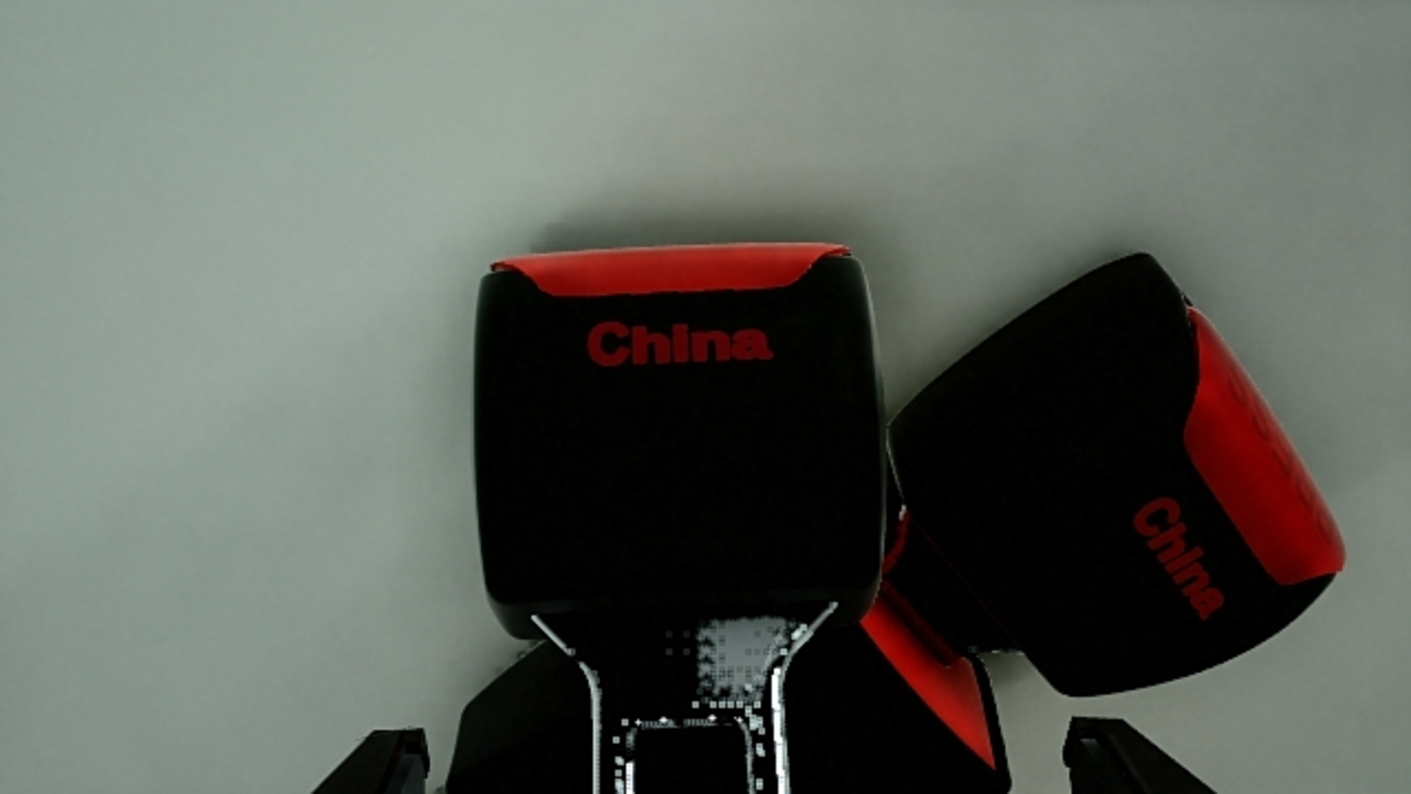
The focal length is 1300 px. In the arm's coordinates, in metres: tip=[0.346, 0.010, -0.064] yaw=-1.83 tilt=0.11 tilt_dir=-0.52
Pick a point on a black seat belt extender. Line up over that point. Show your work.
Black seat belt extender: pixel (602, 462)
Spot straight below the gripper: (744, 563)
Offset right in the image ≈ -0.016 m
Offset up in the image ≈ 0.009 m
Image right, in the arm's axes = (cos(yaw), sin(yaw)) = (cos(-1.83), sin(-1.83)) = (-0.256, -0.967)
Image up, in the arm's axes = (-sin(yaw), cos(yaw)) = (0.967, -0.256)
Move = offset right × image right + offset up × image up = -0.016 × (-0.256, -0.967) + 0.009 × (0.967, -0.256) = (0.013, 0.013) m
Target = tip + move = (0.346, 0.010) + (0.013, 0.013) = (0.359, 0.023) m
Distance to move = √(0.013² + 0.013²) = 0.018 m
Already lined up (within 0.02 m)? 0.018 < 0.02, so yes
